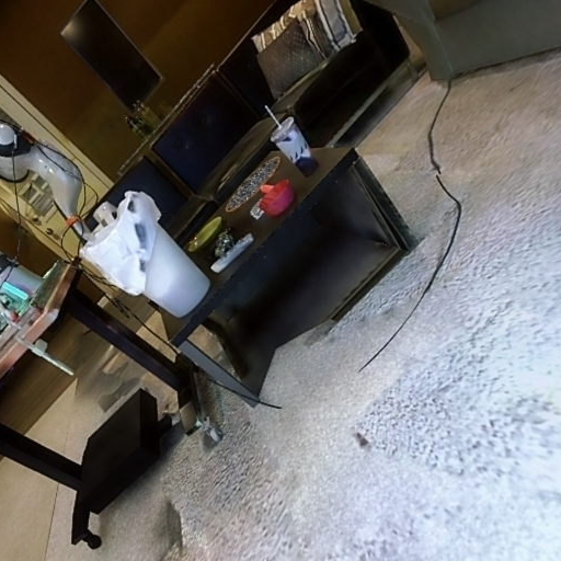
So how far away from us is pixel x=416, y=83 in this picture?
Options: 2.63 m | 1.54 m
2.63 m

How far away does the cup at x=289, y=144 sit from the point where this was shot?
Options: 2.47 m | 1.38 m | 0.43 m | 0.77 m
1.38 m

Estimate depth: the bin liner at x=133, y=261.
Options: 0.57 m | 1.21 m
1.21 m

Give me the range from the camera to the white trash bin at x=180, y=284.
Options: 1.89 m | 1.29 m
1.29 m

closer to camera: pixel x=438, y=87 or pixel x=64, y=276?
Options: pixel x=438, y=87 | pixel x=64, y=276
pixel x=64, y=276

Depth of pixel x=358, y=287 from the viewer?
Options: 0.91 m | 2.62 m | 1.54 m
1.54 m

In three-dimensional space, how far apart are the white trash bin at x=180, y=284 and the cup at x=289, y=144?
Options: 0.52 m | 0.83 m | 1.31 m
0.52 m

